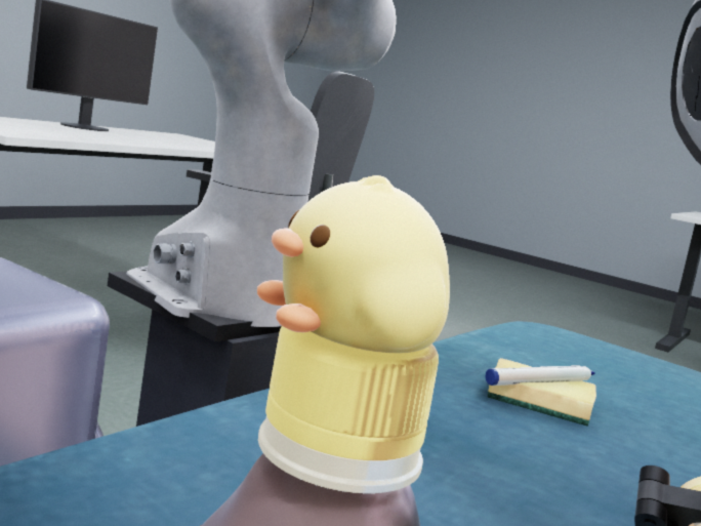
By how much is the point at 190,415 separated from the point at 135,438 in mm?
58

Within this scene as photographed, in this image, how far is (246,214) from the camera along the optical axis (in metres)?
0.768

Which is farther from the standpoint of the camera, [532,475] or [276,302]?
[532,475]

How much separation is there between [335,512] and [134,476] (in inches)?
14.74

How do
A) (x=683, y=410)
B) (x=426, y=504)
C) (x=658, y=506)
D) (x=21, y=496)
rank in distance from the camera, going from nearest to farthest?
(x=658, y=506) → (x=21, y=496) → (x=426, y=504) → (x=683, y=410)

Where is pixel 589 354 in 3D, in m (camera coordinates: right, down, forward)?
(0.295, 0.112, 0.951)

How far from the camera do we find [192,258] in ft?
2.610

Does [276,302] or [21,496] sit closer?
[276,302]

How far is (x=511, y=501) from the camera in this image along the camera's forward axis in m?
0.529

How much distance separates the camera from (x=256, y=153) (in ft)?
2.479

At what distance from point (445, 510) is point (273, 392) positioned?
0.399m

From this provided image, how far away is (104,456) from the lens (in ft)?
1.578

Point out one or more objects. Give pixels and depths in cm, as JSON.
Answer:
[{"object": "yellow kitchen sponge", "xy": [557, 398], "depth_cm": 70.7}]

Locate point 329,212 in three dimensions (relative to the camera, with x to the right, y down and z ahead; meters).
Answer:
(-0.004, -0.008, 0.124)

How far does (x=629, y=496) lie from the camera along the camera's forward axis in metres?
0.573

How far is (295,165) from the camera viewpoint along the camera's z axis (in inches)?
30.45

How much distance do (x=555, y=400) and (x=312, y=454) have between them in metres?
0.620

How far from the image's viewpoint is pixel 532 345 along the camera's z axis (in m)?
0.945
